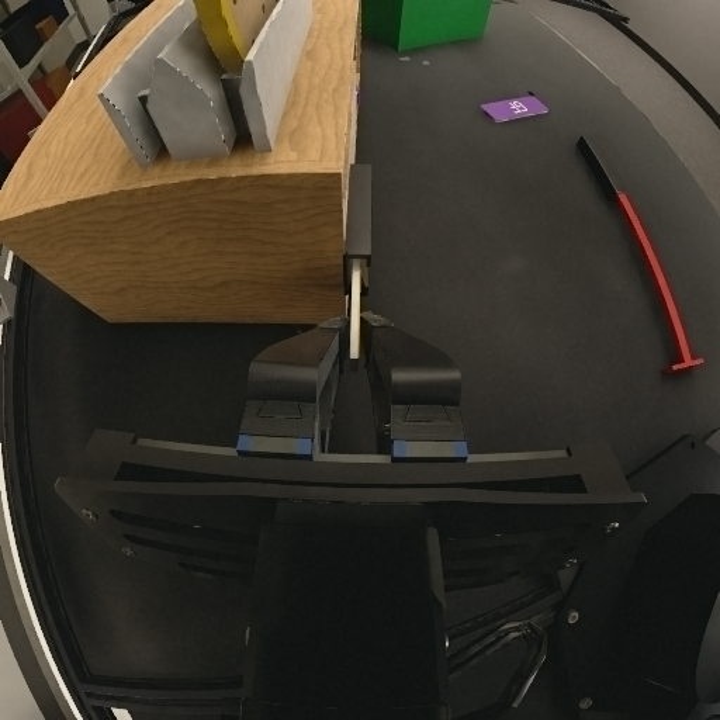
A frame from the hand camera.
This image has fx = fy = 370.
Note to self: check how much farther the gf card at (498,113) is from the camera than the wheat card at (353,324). Around 139mm deeper.
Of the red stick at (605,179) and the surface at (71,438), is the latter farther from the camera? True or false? false
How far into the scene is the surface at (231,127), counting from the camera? 100mm, roughly.
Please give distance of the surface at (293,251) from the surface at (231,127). Roughly 57mm in a straight line.
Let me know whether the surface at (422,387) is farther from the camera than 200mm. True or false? false
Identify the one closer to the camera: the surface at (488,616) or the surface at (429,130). Closer: the surface at (488,616)
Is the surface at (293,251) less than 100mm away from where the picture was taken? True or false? false
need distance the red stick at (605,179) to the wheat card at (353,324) That's roughly 292mm.
